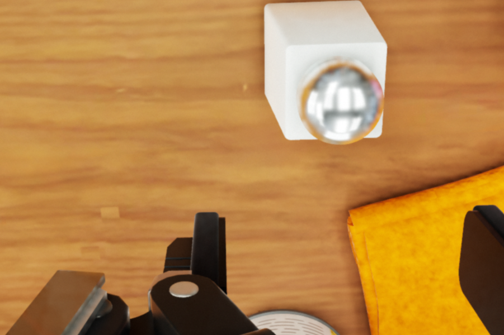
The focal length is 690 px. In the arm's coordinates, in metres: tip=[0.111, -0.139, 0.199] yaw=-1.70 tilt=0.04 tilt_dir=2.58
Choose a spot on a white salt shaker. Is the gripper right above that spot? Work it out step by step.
White salt shaker: at (304, 85)
Spot straight below the gripper: (301, 120)
Offset right in the picture ≈ -0.007 m
Offset up in the picture ≈ 0.033 m
Picture right, in the arm's axes = (cos(yaw), sin(yaw)) = (cos(-1.70), sin(-1.70)) = (-0.129, -0.992)
Picture up, in the arm's axes = (-sin(yaw), cos(yaw)) = (0.992, -0.129)
Move = offset right × picture right + offset up × picture up = -0.007 × (-0.129, -0.992) + 0.033 × (0.992, -0.129) = (0.034, 0.003) m
Target = tip + move = (0.111, -0.139) + (0.034, 0.003) = (0.145, -0.136) m
Distance to move = √(0.034² + 0.003²) = 0.034 m
Lined up (within 0.02 m)? 0.034 ≥ 0.02, so no
